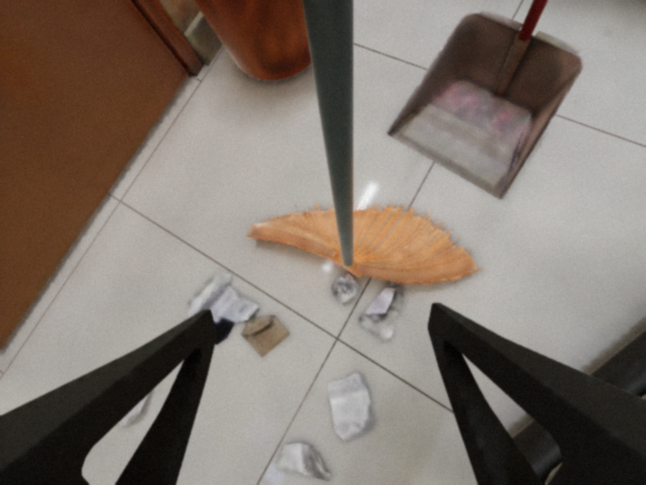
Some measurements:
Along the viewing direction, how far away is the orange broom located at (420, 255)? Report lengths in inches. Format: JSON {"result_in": 20.5}
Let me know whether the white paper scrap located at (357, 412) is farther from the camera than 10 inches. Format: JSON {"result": true}
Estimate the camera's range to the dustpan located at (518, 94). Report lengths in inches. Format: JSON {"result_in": 21.6}
